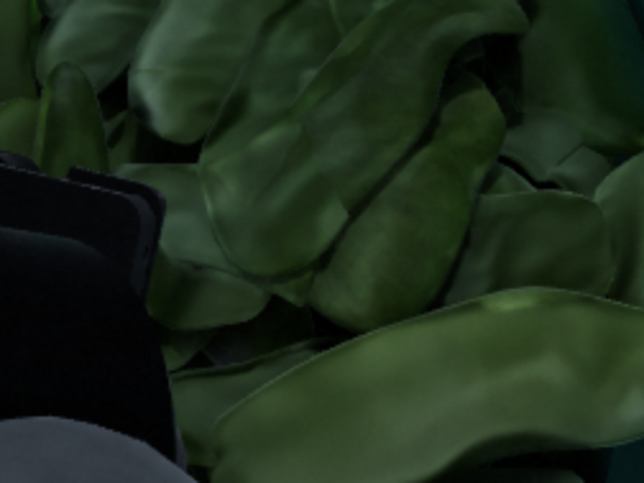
Operator: Find the distance between the green pod near (481, 379) and the camera. Give it in centimeters. Just the number.
Robot: 62
Operator: Camera-to-point at (525, 62) range in centimeters? Just the number.
Robot: 68
Operator: how far away is the point at (522, 376) from the camera in this shot
Give it in centimeters. Just the number.
Robot: 62
Operator: Please compute the straight-line distance between the green pod near (481, 379) and the point at (387, 310). Give it in centimeters. Just the number.
Robot: 3
Operator: Depth estimate for the point at (504, 402), please. Give it in centimeters. Just the number.
Robot: 62
